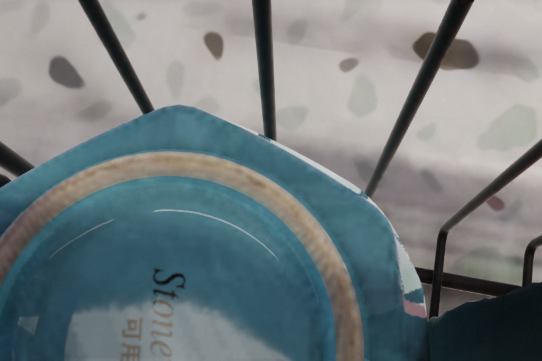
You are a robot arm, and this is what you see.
Lateral shift needed to align the end effector with the black wire dish rack located at x=507, y=175? Answer in a sentence. Answer: Centering the tool tip on the black wire dish rack located at x=507, y=175 calls for a sideways translation of 6.3 cm right.
Project the fingertip-to-black wire dish rack located at x=507, y=175 vector onto the approach axis: how long is it? Answer in a sentence. Answer: Along the tool axis, the black wire dish rack located at x=507, y=175 sits beyond the tool tip by 3.2 cm.
